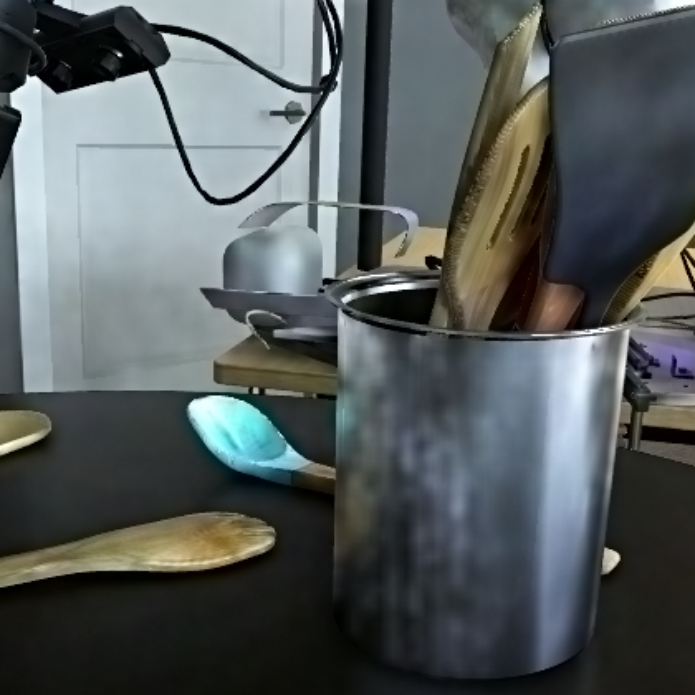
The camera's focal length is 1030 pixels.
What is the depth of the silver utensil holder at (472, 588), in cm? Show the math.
Physical size: about 12.4 cm
Edges: (335, 458), (610, 501)
Size in the image = sqrt((610 - 335)^2 + (501 - 458)^2) = 278 px
Depth = focal length * physical size / size in the image = 1030 * 12.4 / 278 = 45.9 cm
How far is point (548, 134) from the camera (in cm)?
34.9
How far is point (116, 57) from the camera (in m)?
0.645
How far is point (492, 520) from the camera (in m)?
0.428
